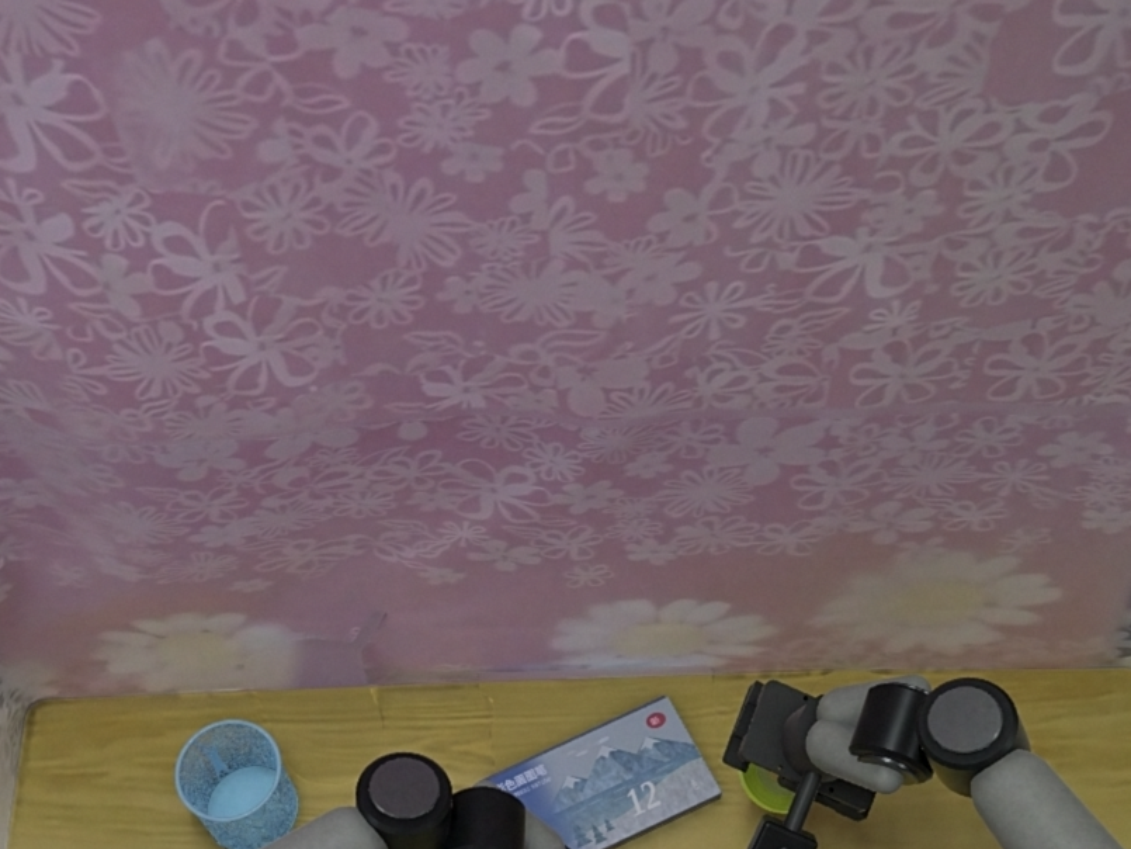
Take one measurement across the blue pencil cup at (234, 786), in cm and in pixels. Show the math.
True span ≈ 8.5 cm
Opposite edges: (189, 809), (282, 763)
Apparent span = sqrt((282 - 189)^2 + (809 - 763)^2) = 104 px
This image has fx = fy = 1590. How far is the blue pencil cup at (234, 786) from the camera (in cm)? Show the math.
Distance from the camera = focal length * true span / apparent span = 1590 * 8.5 / 104 = 130.0 cm
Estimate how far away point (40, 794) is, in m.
1.436
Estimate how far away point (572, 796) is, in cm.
137.7
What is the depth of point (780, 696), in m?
1.181
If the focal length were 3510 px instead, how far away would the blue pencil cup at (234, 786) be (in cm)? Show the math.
Distance from the camera = focal length * true span / apparent span = 3510 * 8.5 / 104 = 286.9 cm
